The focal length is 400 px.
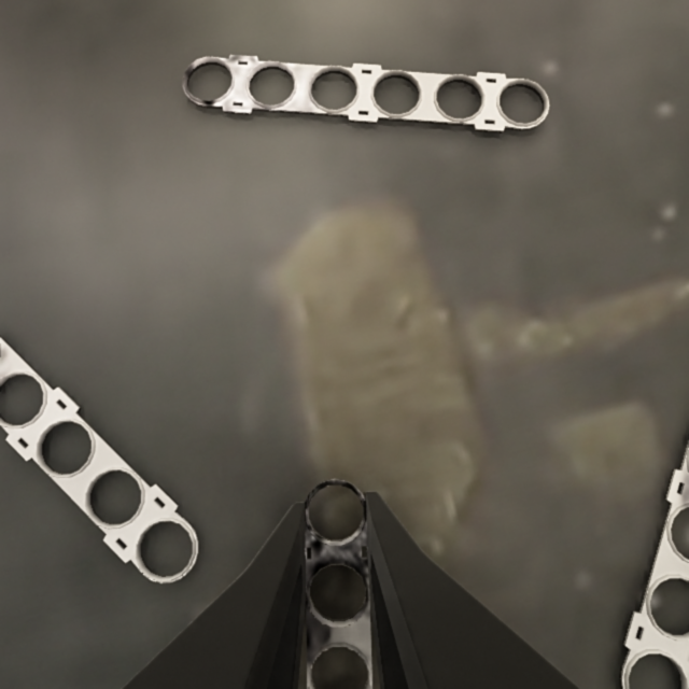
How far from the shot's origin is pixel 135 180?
124mm

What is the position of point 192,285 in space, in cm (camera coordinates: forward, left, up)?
(11.9, 4.6, 1.8)

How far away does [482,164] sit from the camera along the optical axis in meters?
0.12

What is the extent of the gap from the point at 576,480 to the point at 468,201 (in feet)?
0.29

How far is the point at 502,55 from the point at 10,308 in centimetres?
17.4

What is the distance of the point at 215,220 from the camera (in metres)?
0.12

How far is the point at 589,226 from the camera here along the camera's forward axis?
0.12 m

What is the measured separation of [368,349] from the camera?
11.7 cm

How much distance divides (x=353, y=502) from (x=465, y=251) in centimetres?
8.1

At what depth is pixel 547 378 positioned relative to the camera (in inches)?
4.56

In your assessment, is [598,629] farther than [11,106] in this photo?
No

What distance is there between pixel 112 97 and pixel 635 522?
20.3 cm

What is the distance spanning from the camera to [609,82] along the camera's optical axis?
12.9cm

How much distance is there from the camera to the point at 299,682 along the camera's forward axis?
10.5 cm

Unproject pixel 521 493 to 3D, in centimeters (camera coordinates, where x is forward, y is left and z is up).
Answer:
(11.2, -5.0, -4.2)
